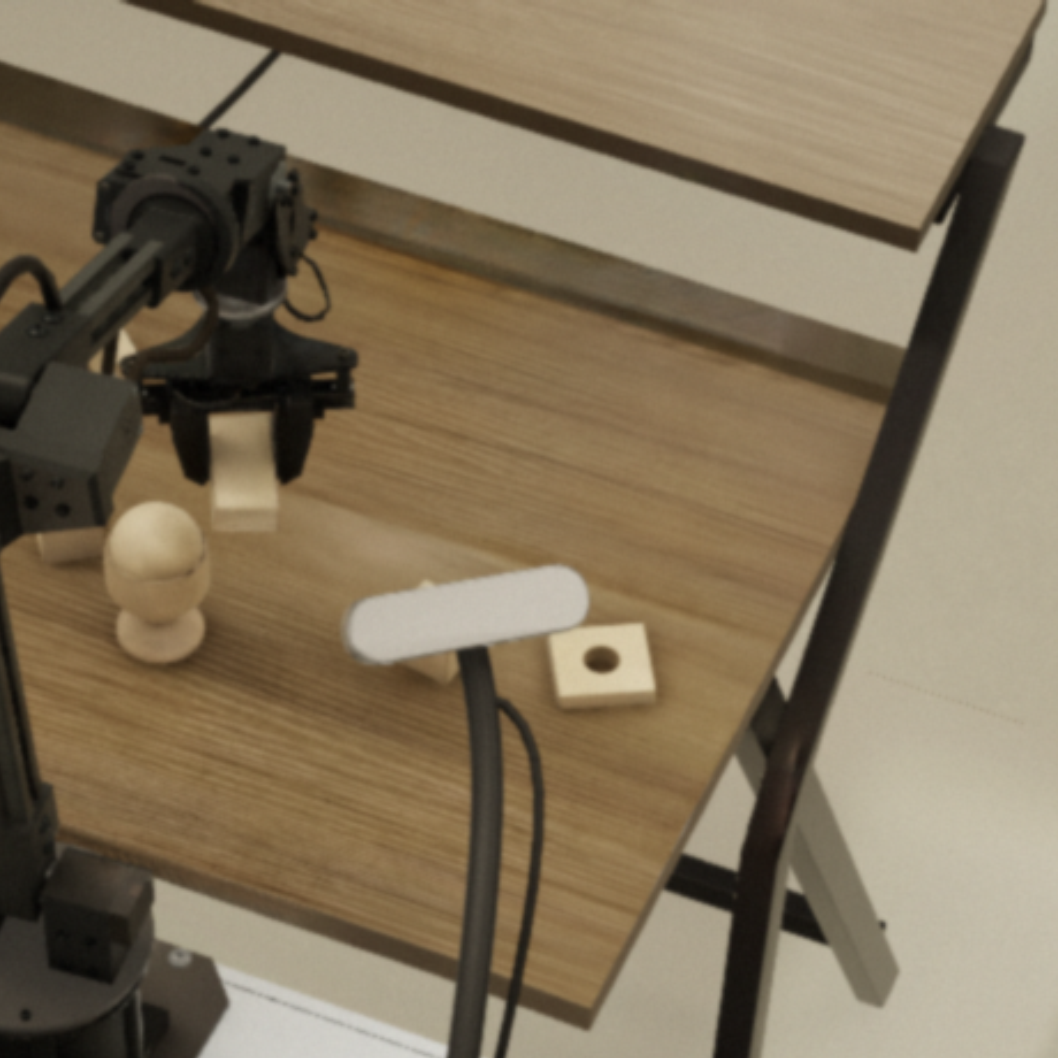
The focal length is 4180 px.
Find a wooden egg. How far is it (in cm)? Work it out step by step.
Position in the image: (157, 557)
Opposite edges: (110, 541), (201, 541)
Size in pixels = 201 - 110 = 91 px
True size: about 4.1 cm
Depth = focal length * true size / size in pixels = 4180 * 4.1 / 91 = 188.3 cm
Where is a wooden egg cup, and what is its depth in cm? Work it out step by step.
Position in the image: (143, 626)
Opposite edges: (110, 594), (204, 594)
Size in pixels = 204 - 110 = 94 px
True size: about 4.3 cm
Depth = focal length * true size / size in pixels = 4180 * 4.3 / 94 = 191.2 cm
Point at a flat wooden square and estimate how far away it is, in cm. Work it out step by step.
Position in the image: (631, 679)
Opposite edges: (552, 671), (650, 661)
Size in pixels = sqrt((650 - 552)^2 + (671 - 661)^2) = 99 px
True size: about 4.7 cm
Depth = focal length * true size / size in pixels = 4180 * 4.7 / 99 = 198.4 cm
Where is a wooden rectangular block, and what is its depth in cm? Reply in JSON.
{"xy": [254, 502], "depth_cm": 185.5}
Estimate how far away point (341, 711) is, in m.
1.943
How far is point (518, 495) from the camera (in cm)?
204.3
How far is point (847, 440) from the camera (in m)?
2.091
